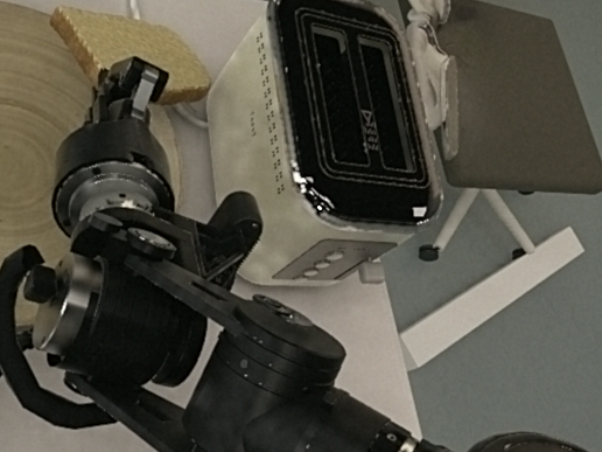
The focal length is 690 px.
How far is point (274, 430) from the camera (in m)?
0.311
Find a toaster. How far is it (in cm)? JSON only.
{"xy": [341, 195], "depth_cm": 55.4}
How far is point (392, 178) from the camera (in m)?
0.590
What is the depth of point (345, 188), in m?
0.559
